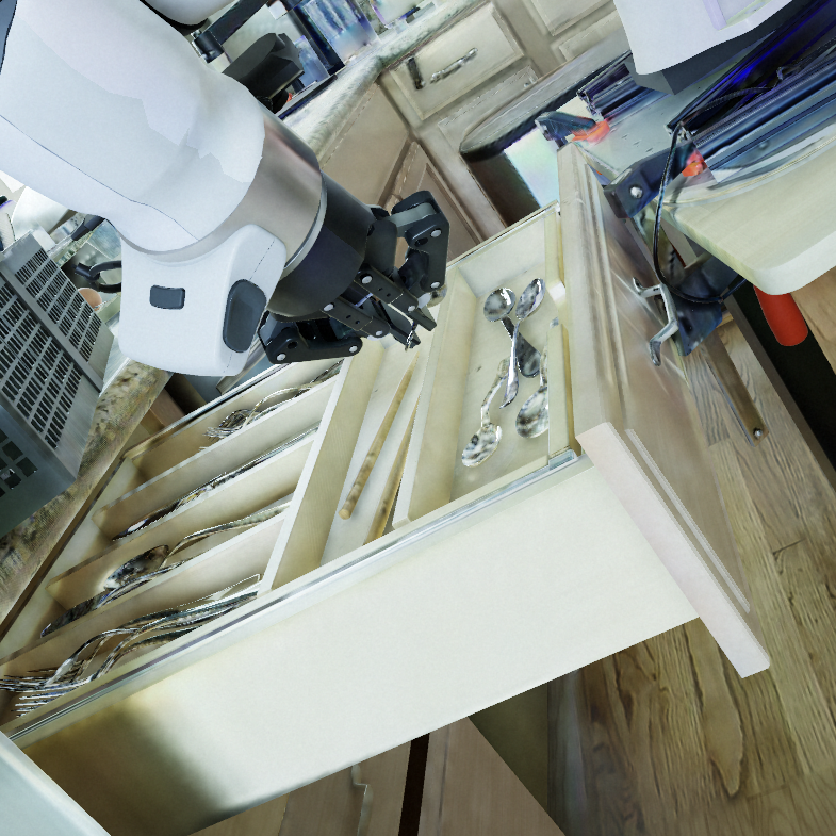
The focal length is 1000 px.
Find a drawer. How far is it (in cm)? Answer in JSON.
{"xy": [452, 61], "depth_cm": 243.4}
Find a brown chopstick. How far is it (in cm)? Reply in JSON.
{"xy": [379, 442], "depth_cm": 71.5}
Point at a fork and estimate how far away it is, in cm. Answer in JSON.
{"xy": [230, 600], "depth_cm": 63.6}
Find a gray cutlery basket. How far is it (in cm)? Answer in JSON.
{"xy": [53, 363], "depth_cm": 81.5}
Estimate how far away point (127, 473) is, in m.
0.96
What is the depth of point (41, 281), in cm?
97.1
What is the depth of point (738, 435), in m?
1.91
